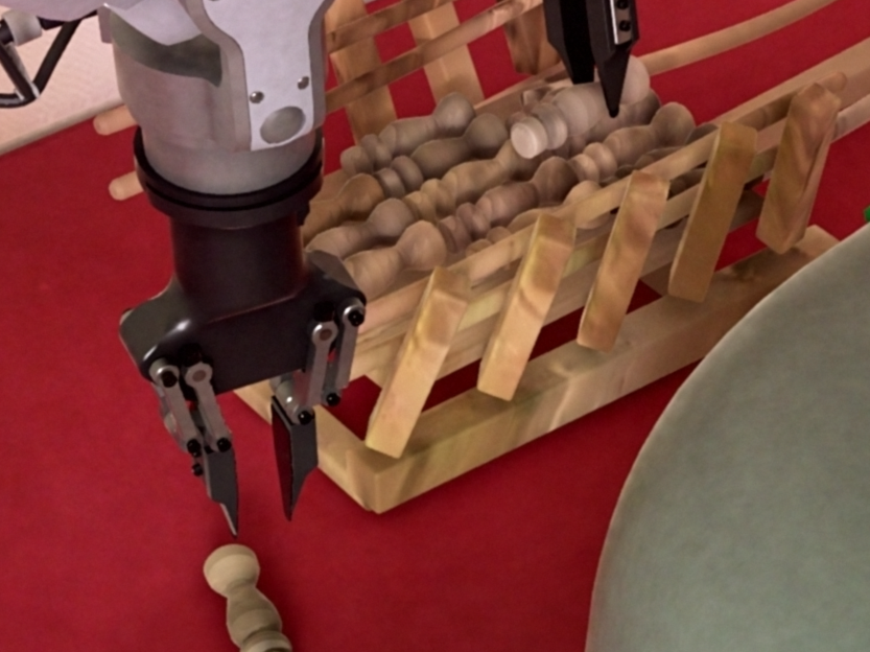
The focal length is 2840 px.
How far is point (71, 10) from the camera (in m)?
0.858
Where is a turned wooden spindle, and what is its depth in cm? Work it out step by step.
Location: (261, 616)
Endpoints: (228, 629), (276, 609)
Size in pixels = sqrt((276 - 228)^2 + (629 - 609)^2) = 52 px
Actual size: about 2.2 cm
Distance = focal length * actual size / size in pixels = 2840 * 2.2 / 52 = 120.2 cm
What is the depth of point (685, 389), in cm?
96.4
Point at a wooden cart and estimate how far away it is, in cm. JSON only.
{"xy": [532, 402], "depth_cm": 126.9}
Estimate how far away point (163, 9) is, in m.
0.939
